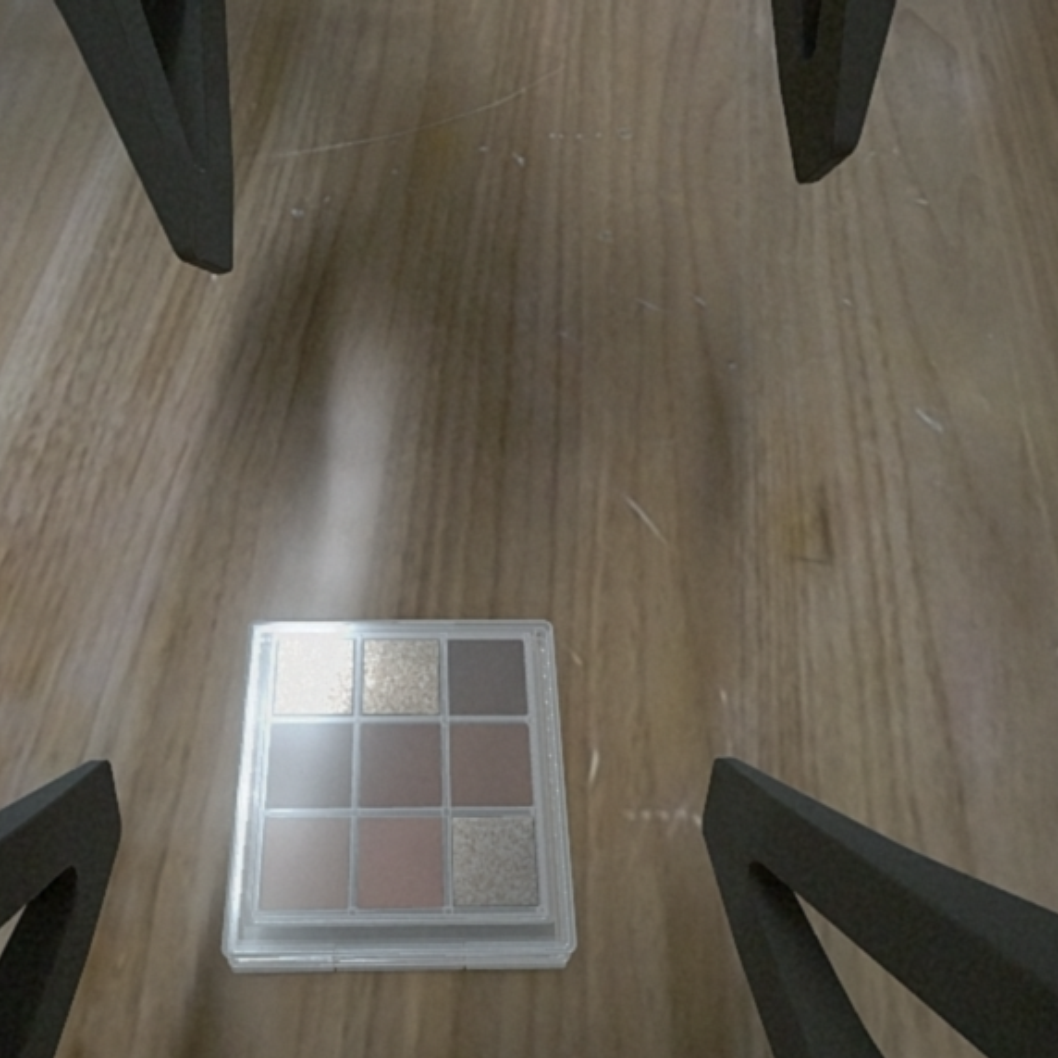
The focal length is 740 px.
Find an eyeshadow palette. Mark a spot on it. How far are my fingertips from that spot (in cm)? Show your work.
Where the fingertips would meet: at (415, 791), depth ≈ 11.3 cm
Eyeshadow palette: at (370, 785), depth ≈ 15.4 cm
Forward = object depth - fingertip depth = 15.4 - 11.3 = 4.1 cm
Right of the fingertips ≈ -1.0 cm
Down from the fingertips ≈ 1.3 cm
Total distance = √(forward² + right² + down²) = √(4.1² + (-1.0)² + 1.3²) = 4.4 cm
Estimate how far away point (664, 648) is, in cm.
18.0
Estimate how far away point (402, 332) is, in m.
0.21
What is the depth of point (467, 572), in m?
0.18
